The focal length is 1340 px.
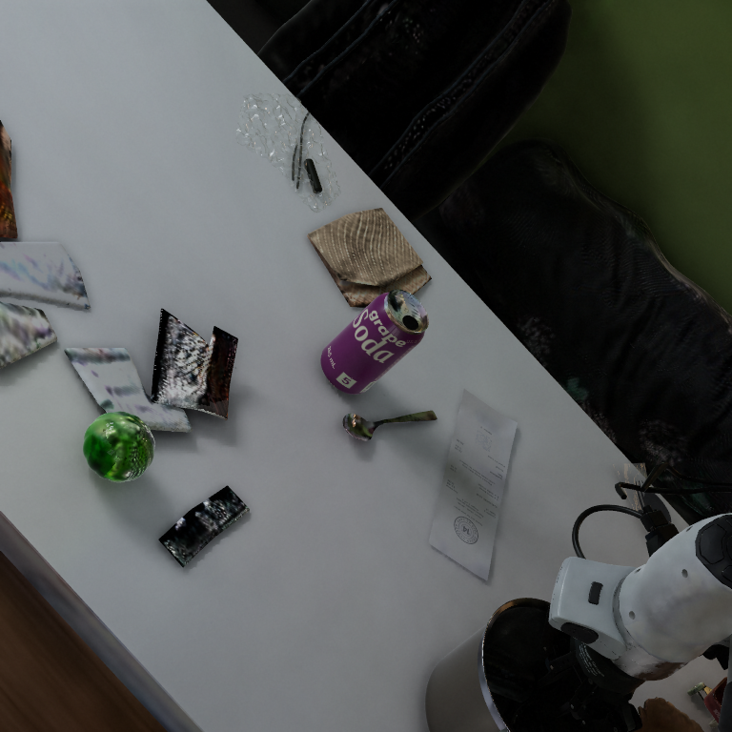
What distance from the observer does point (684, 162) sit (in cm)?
212.2

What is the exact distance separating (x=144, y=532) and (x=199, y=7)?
78.7cm

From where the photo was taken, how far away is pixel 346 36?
1824 millimetres

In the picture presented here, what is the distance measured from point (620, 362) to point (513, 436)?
533mm

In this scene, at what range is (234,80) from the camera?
1658 mm

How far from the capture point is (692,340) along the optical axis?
2051 mm

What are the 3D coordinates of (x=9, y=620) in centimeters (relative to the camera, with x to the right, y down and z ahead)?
(-50.7, 36.3, 190.8)

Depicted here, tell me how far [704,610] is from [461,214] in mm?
1139

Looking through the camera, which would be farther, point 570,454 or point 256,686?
point 570,454

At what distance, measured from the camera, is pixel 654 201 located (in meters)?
2.17

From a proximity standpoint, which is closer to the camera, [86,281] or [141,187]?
[86,281]

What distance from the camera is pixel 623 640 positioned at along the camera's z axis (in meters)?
1.17

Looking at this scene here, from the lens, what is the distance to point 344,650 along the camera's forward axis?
4.126ft

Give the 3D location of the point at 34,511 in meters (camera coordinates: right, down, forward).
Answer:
(-0.281, 0.123, 1.140)

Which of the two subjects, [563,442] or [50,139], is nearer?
[50,139]

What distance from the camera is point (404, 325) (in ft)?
4.55

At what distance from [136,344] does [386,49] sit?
2.336ft

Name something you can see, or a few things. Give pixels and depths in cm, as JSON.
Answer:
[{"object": "white paper", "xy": [478, 440], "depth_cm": 154.8}, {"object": "purple soda can", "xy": [387, 314], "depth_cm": 138.1}, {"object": "small brown-white wrapper", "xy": [190, 379], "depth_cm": 130.3}]
